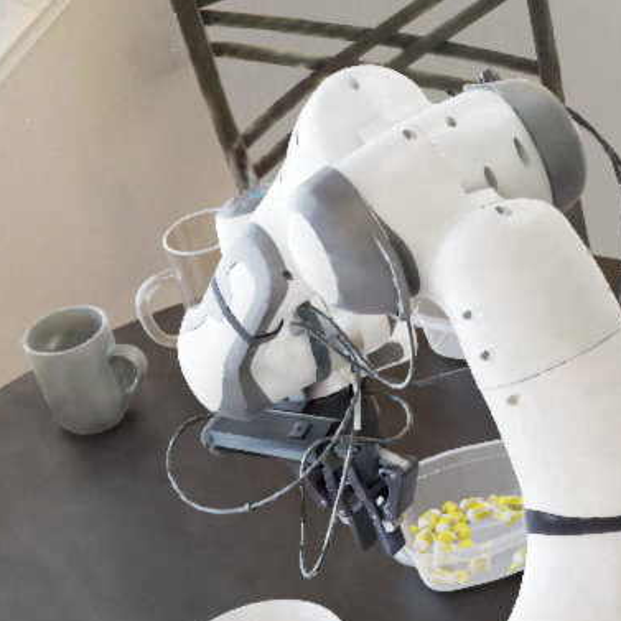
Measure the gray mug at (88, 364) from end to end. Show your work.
True size ~ 12.9 cm
Edges: (61, 309), (118, 423)
Size in the image = sqrt((118 - 61)**2 + (423 - 309)**2) = 127 px
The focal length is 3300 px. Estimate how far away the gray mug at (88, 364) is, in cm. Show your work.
Distance = focal length * true size / size in the image = 3300 * 12.9 / 127 = 335.2 cm
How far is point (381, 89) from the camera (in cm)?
232.4
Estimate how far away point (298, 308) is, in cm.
260.2
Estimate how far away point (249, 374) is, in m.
2.581
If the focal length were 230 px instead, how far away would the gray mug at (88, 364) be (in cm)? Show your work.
Distance = focal length * true size / size in the image = 230 * 12.9 / 127 = 23.4 cm
